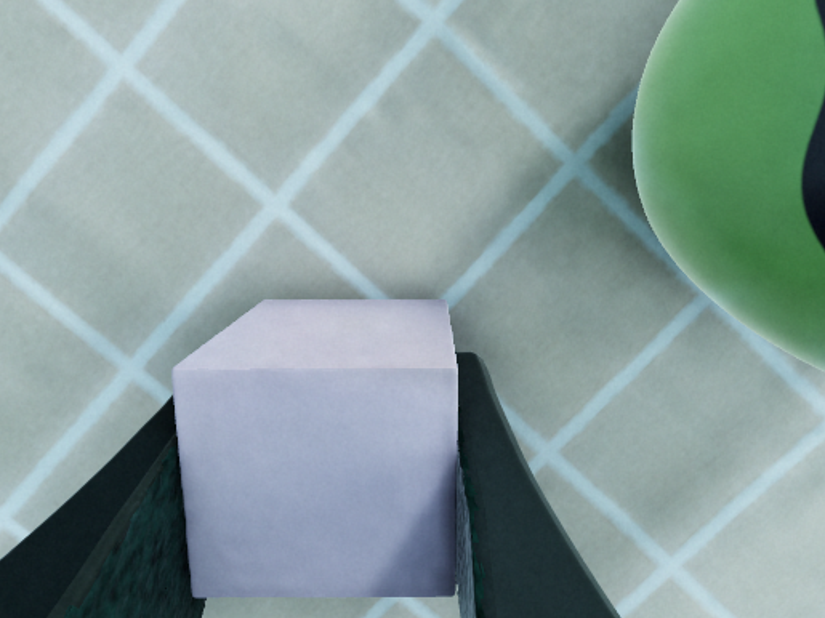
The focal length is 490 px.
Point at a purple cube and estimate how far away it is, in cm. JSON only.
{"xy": [335, 417], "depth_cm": 6.7}
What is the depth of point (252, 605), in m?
0.113
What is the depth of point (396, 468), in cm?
6.8
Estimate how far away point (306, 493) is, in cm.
6.9
